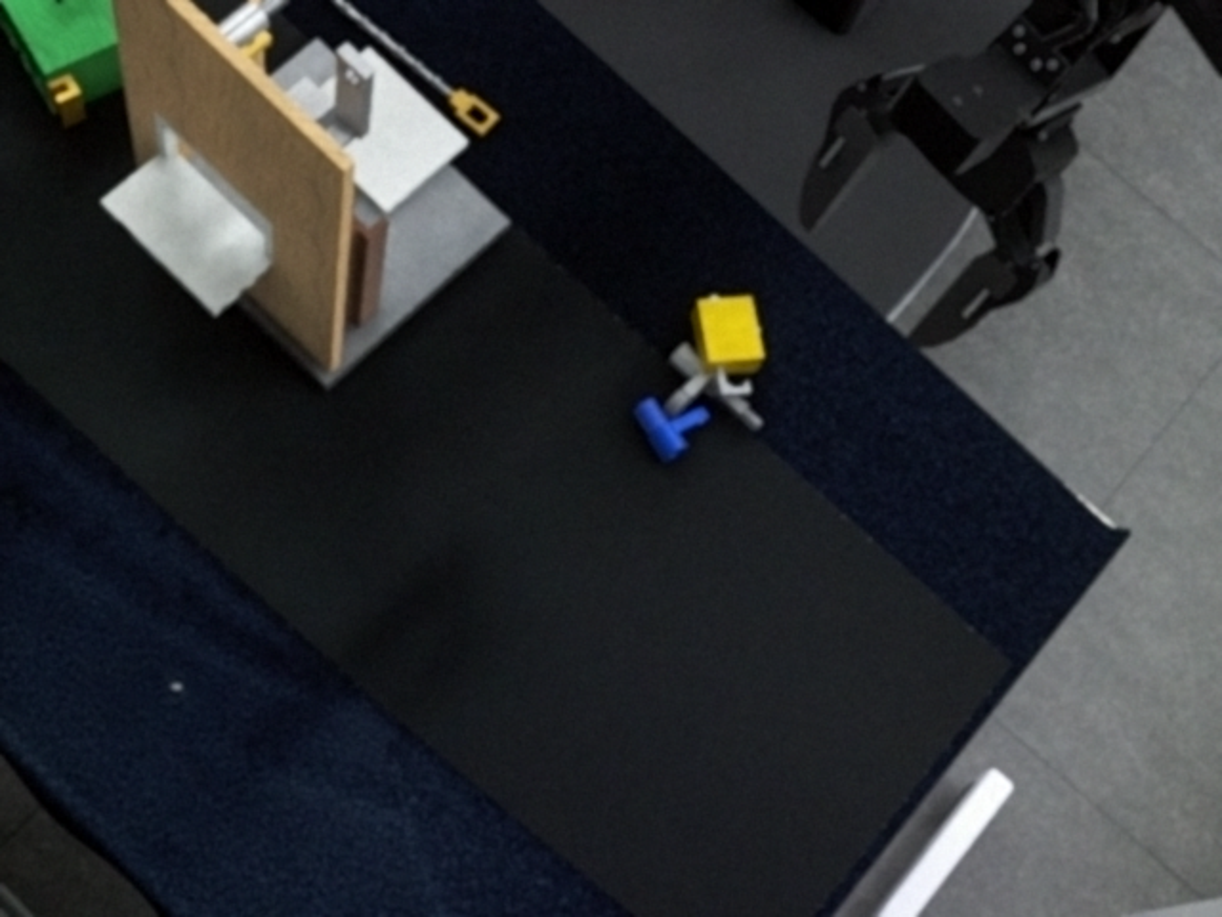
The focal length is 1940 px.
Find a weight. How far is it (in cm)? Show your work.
Location: (724, 327)
Edge pixels: (719, 298), (739, 395)
Span in pixels = √((739 − 719)² + (395 − 298)²) = 99 px
Physical span ≈ 6.6 cm
Depth = focal length × physical span ÷ span in pixels = 1940 × 6.6 ÷ 99 = 129.3 cm
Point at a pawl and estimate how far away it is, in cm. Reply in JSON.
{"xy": [663, 436], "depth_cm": 124.3}
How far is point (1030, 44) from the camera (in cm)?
97.0
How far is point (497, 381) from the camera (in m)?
1.255
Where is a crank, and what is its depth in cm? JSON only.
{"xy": [709, 383], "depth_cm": 126.1}
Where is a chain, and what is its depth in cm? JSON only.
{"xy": [461, 102], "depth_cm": 130.4}
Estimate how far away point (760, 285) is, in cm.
130.8
